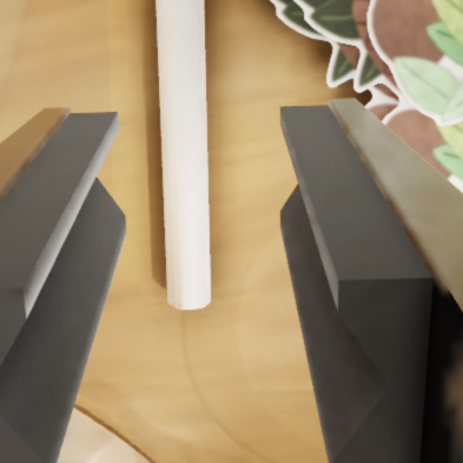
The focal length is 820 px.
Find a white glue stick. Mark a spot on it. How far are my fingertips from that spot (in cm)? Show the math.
Where the fingertips would meet: pixel (200, 172), depth ≈ 13.1 cm
White glue stick: pixel (184, 13), depth ≈ 18.3 cm
Forward = object depth − fingertip depth = 18.3 − 13.1 = 5.2 cm
Right of the fingertips ≈ -0.4 cm
Down from the fingertips ≈ -4.0 cm
Total distance = √(forward² + right² + down²) = √(5.2² + (-0.4)² + (-4.0)²) = 6.6 cm
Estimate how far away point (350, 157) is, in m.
0.099
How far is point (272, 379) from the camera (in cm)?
22.1
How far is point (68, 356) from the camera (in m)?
0.088
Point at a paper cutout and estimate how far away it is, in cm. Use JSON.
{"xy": [338, 65], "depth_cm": 18.9}
